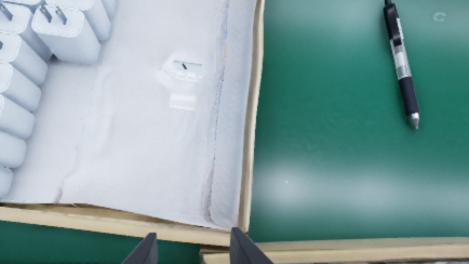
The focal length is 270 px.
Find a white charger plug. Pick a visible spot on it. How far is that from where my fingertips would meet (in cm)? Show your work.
Where the fingertips would meet: pixel (193, 241), depth ≈ 11.3 cm
White charger plug: pixel (55, 30), depth ≈ 22.3 cm
Ahead = object depth - fingertip depth = 22.3 - 11.3 = 11.0 cm
Right of the fingertips ≈ -11.7 cm
Down from the fingertips ≈ -14.0 cm
Distance = √(ahead² + right² + down²) = √(11.0² + (-11.7)² + (-14.0)²) = 21.3 cm
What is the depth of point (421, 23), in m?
0.292
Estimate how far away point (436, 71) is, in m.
0.280
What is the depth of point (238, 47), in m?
0.273
